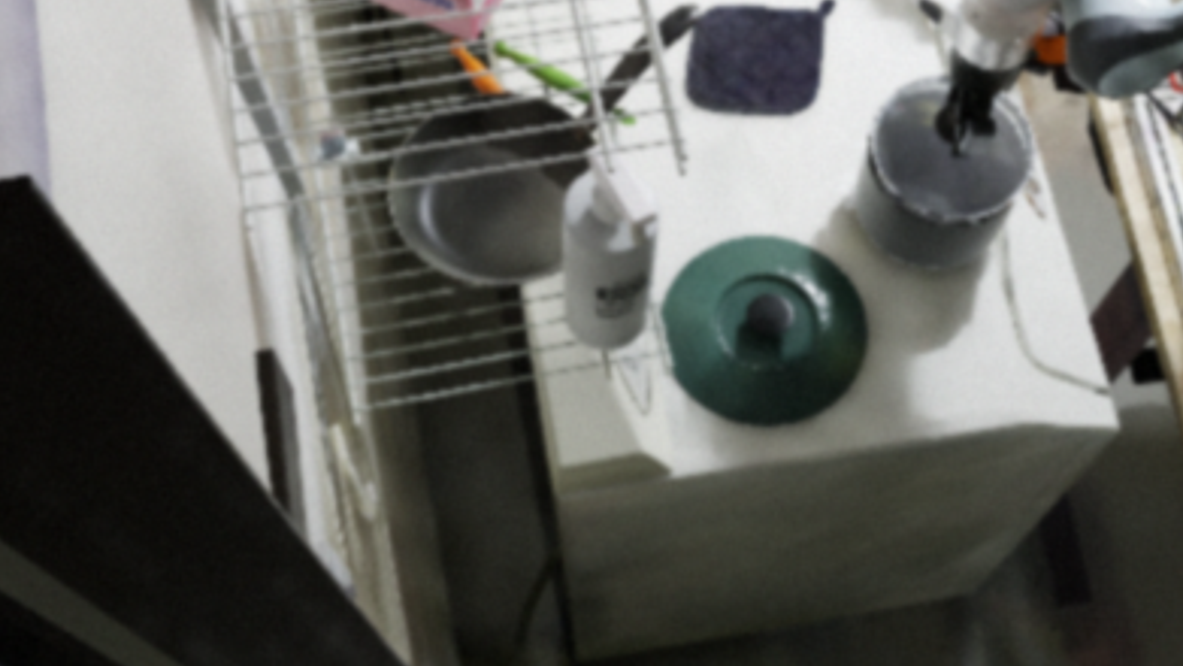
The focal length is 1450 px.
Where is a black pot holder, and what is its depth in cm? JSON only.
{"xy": [751, 59], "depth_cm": 182.5}
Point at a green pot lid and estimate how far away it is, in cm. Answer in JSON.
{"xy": [763, 358], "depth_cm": 167.5}
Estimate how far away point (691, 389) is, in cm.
166.6
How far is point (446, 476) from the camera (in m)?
2.552
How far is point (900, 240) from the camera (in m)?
1.694
